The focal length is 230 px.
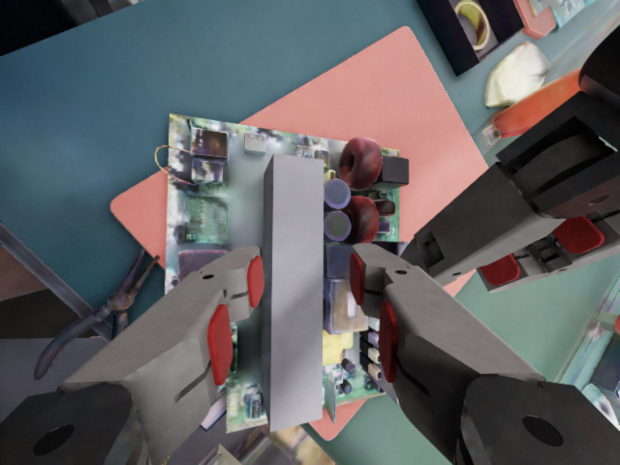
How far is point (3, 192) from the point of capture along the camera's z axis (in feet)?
0.684

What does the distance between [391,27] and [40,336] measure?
3.257ft

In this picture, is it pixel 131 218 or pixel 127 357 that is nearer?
pixel 127 357

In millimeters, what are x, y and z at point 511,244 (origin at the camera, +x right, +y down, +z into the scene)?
(107, 6, 122)

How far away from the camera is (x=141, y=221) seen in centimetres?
23.3

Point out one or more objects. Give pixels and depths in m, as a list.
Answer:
- yellow tape roll (481,24): 0.391 m
- needle nose pliers (118,299): 0.223 m

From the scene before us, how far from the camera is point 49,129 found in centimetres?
22.0

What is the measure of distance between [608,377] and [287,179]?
0.776 metres

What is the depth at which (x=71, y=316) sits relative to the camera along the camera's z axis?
57.9 cm

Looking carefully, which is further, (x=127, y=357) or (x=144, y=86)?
(x=144, y=86)

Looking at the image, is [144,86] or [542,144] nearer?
[542,144]

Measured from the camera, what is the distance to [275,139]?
27.5 cm

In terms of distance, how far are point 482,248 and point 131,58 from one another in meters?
0.363

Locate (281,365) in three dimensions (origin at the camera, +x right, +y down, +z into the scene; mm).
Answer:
(-25, 119, 203)

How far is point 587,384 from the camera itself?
487 millimetres

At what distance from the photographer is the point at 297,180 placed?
21.2cm

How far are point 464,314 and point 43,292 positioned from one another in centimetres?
86.9

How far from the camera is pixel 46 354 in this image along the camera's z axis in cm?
20.9
